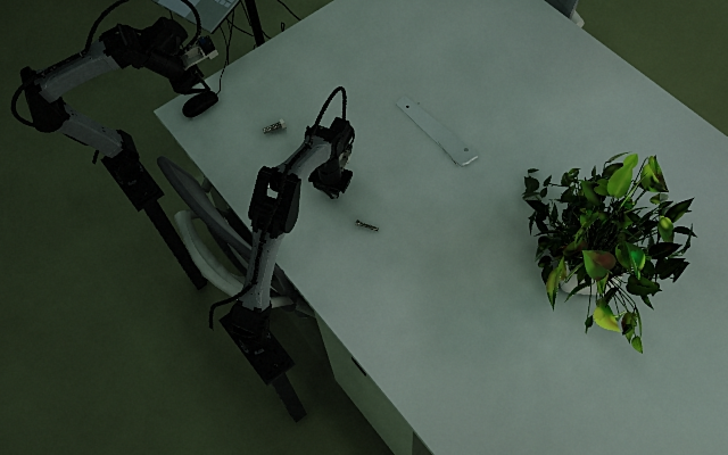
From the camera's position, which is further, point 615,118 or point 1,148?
point 1,148

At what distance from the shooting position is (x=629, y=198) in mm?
1607

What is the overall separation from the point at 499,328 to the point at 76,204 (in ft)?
6.130

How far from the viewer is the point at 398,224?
1.890 meters

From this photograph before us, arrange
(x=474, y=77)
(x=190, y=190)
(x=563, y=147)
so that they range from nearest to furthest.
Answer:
1. (x=190, y=190)
2. (x=563, y=147)
3. (x=474, y=77)

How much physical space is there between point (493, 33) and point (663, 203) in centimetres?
87.5

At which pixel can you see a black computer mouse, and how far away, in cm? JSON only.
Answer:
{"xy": [191, 109], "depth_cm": 207.1}

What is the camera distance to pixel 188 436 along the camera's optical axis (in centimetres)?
239.0

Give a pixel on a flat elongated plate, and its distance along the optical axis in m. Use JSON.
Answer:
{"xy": [457, 155], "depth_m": 1.979}

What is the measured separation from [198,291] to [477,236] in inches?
47.60

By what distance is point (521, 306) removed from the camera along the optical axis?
176.5cm

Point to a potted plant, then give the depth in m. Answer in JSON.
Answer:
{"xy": [584, 243], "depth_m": 1.568}

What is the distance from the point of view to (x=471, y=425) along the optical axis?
163.6 centimetres

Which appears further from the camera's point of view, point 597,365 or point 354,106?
point 354,106

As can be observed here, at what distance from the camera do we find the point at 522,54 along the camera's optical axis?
2138 mm

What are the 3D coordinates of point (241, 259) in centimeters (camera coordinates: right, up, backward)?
(-36.3, -9.6, -212.3)

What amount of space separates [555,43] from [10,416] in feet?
7.135

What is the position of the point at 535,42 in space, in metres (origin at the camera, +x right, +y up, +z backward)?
(0.516, 0.557, -2.156)

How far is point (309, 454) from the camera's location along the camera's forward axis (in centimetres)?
234.1

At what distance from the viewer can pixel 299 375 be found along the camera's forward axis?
2467 millimetres
